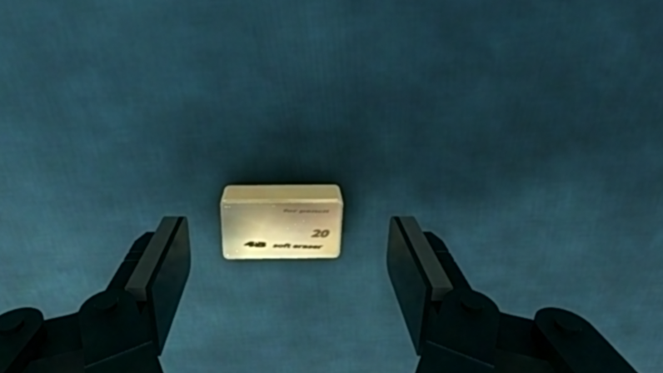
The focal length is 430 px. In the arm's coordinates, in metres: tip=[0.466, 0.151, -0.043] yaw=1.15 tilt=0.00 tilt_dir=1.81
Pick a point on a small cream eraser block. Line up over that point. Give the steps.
Small cream eraser block: pixel (256, 226)
Where the gripper would land: (288, 223)
Gap right in the image ≈ -0.012 m
Gap up in the image ≈ -0.001 m
Image right, in the arm's axes = (cos(yaw), sin(yaw)) = (cos(1.15), sin(1.15)) = (0.408, 0.913)
Image up, in the arm's axes = (-sin(yaw), cos(yaw)) = (-0.913, 0.408)
Move = gap right × image right + gap up × image up = -0.012 × (0.408, 0.913) + (-0.001) × (-0.913, 0.408) = (-0.004, -0.011) m
New position = tip + move = (0.466, 0.151) + (-0.004, -0.011) = (0.462, 0.140) m
Distance to move = √((-0.004)² + (-0.011)²) = 0.012 m
Lined up to begin with (within 0.02 m)? 0.012 < 0.02, so yes
